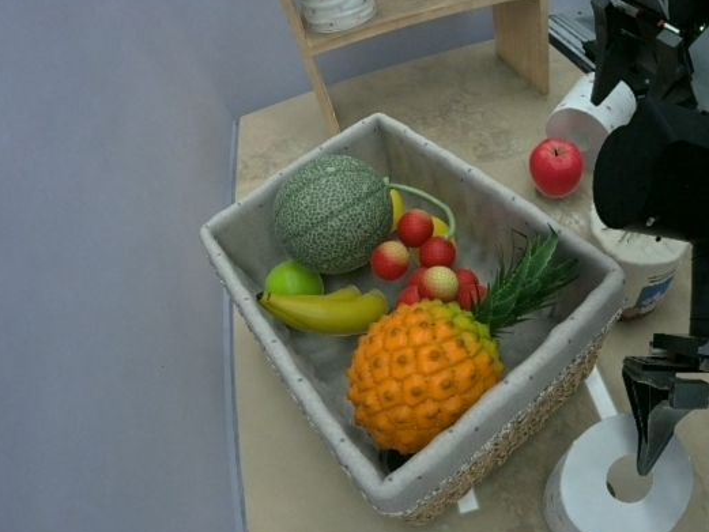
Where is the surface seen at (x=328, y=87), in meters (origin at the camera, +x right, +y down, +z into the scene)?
(-0.059, -0.384, 0.920)

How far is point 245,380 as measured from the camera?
54.9cm

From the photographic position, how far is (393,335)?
0.32 m

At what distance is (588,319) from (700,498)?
26.4cm

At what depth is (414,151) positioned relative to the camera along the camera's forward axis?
18.52 inches

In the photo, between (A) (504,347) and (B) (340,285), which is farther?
(B) (340,285)

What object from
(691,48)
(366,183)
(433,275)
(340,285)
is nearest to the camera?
(433,275)

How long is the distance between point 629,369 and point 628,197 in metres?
0.12

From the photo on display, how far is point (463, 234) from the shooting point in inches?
19.24

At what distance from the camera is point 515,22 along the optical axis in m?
0.70

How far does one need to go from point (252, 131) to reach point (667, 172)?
2.759 feet

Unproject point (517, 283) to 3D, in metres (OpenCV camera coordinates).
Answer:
(0.123, 0.014, 0.324)

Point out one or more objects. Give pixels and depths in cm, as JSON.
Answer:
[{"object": "yellow fruit", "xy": [338, 313], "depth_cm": 40.5}, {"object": "round green fruit", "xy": [344, 202], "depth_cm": 40.6}, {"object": "white toilet paper roll", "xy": [664, 489], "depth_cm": 24.9}, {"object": "red apple", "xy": [554, 170], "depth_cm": 53.3}, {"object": "wooden shelf", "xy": [399, 2], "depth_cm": 62.1}, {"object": "orange pineapple", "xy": [414, 387], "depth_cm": 29.2}]

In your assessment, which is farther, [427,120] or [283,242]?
[427,120]

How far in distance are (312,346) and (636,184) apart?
37.0 centimetres

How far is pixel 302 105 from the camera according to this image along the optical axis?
2.961ft

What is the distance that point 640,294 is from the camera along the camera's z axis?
1.314 feet

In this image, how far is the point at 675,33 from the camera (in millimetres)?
278
